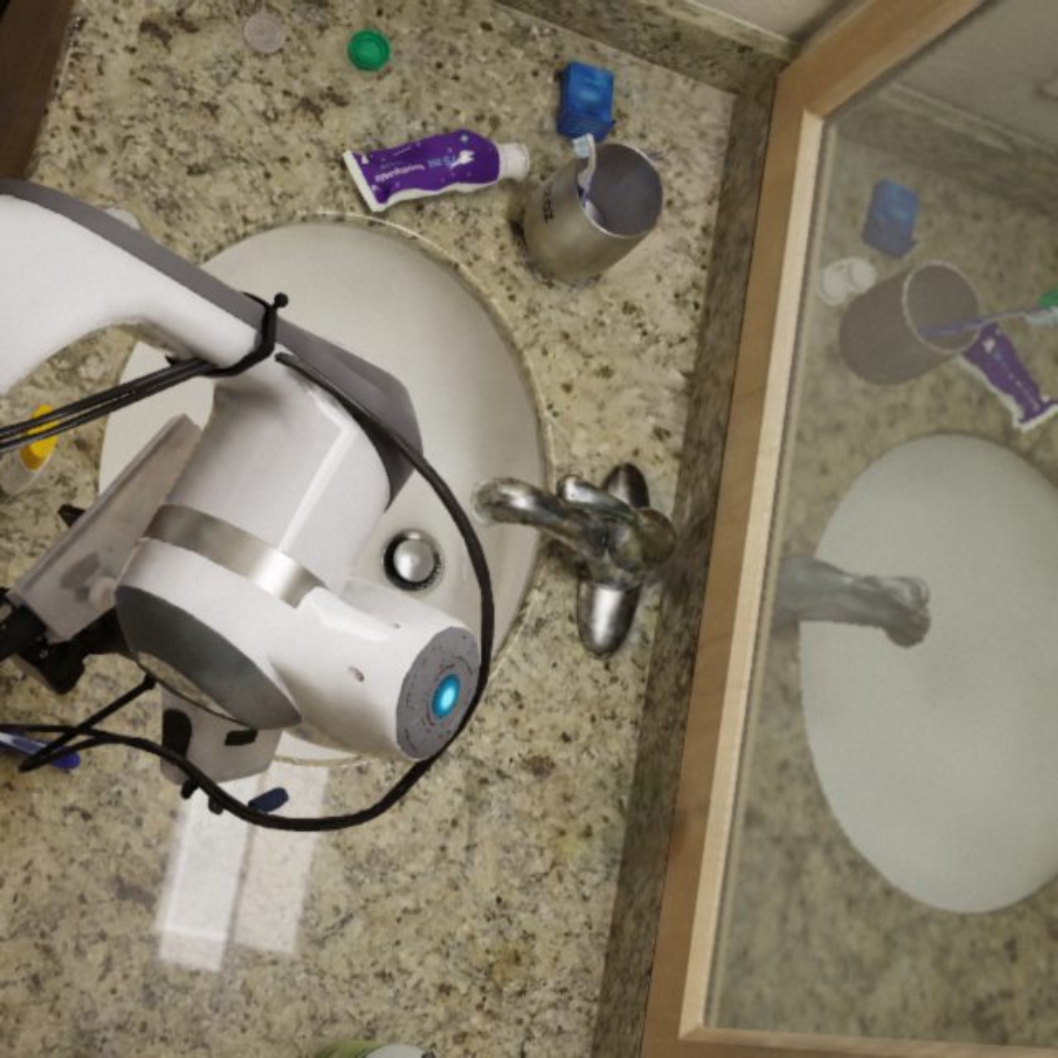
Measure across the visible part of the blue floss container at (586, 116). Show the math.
True span ≈ 4.3 cm
Edge pixels: (560, 98), (611, 106)
Apparent span = sqrt((611 - 560)^2 + (106 - 98)^2) = 52 px
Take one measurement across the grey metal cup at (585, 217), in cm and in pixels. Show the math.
True span ≈ 12.1 cm
Edge pixels: (535, 260), (651, 161)
Apparent span = sqrt((651 - 535)^2 + (260 - 161)^2) = 153 px
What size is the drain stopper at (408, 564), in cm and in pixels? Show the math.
True span ≈ 3.7 cm
Edge pixels: (398, 575), (428, 546)
Apparent span = sqrt((428 - 398)^2 + (575 - 546)^2) = 42 px
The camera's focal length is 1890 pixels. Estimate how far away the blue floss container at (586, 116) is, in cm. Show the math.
Distance = focal length * true span / apparent span = 1890 * 4.3 / 52 = 156.3 cm
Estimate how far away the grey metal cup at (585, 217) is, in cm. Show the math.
Distance = focal length * true span / apparent span = 1890 * 12.1 / 153 = 149.5 cm
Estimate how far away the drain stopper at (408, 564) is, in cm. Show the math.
Distance = focal length * true span / apparent span = 1890 * 3.7 / 42 = 166.5 cm
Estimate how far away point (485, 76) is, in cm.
154.8
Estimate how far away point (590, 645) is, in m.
1.47
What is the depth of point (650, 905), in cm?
138.5
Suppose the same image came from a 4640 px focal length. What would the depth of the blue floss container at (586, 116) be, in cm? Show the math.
Distance = focal length * true span / apparent span = 4640 * 4.3 / 52 = 383.7 cm
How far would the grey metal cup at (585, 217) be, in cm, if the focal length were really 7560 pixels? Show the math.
Distance = focal length * true span / apparent span = 7560 * 12.1 / 153 = 597.9 cm
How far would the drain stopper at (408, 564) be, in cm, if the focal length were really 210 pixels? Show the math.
Distance = focal length * true span / apparent span = 210 * 3.7 / 42 = 18.5 cm
